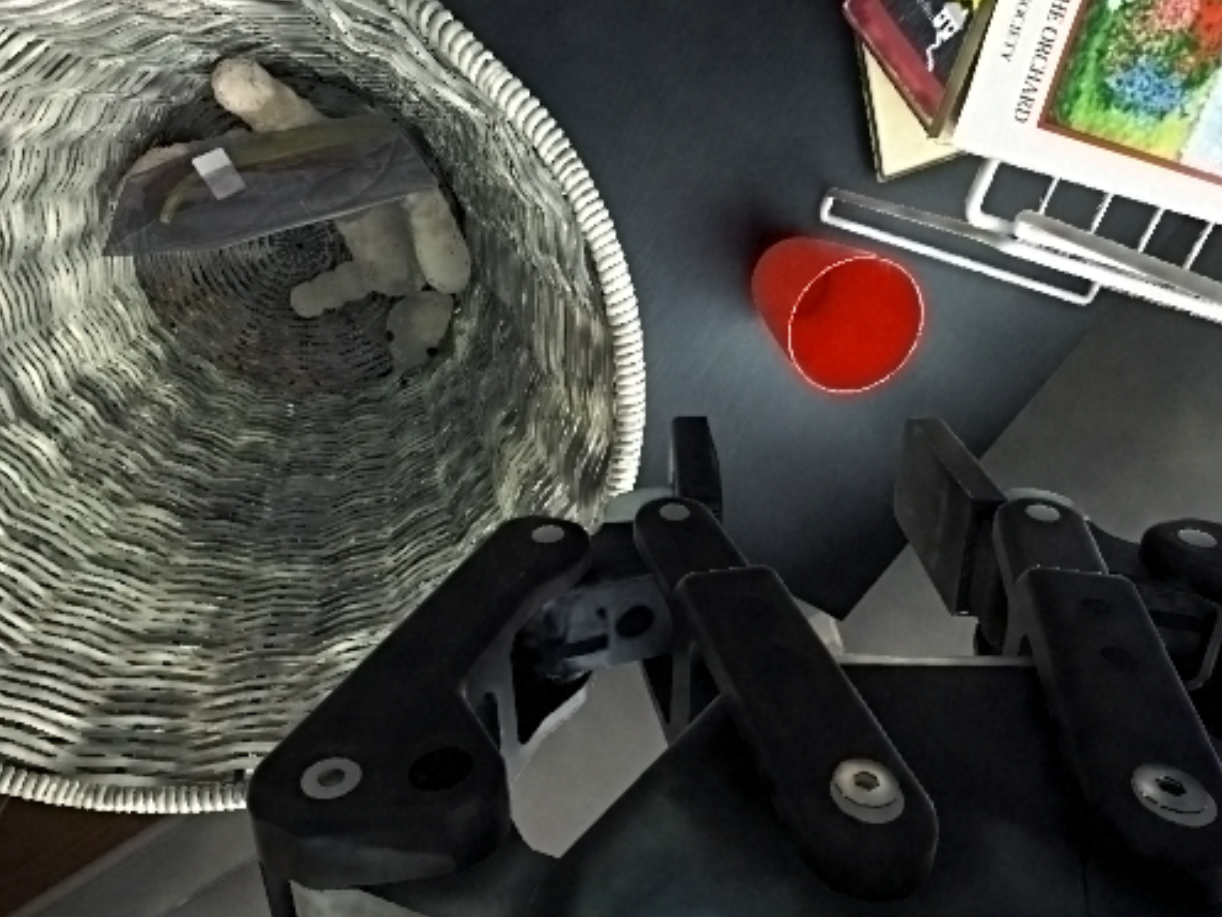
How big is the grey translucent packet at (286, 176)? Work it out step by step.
Real size ~ 15.1 cm
Edges: (111, 225), (408, 142)
Size in the image = sqrt((408 - 111)**2 + (225 - 142)**2) = 308 px
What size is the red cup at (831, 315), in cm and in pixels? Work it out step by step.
Real size ~ 10.2 cm
Edges: (751, 289), (916, 344)
Size in the image = sqrt((916 - 751)**2 + (344 - 289)**2) = 174 px
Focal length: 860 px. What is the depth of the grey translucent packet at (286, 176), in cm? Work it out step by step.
Distance from the camera = focal length * real size / size in the image = 860 * 15.1 / 308 = 42.2 cm
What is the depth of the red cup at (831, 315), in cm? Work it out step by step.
Distance from the camera = focal length * real size / size in the image = 860 * 10.2 / 174 = 50.4 cm
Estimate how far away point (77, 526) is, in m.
0.38
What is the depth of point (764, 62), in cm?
49.3
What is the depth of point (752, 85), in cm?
49.7
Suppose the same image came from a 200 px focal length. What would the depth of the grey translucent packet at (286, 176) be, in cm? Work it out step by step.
Distance from the camera = focal length * real size / size in the image = 200 * 15.1 / 308 = 9.8 cm
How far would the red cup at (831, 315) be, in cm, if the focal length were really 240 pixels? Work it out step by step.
Distance from the camera = focal length * real size / size in the image = 240 * 10.2 / 174 = 14.1 cm
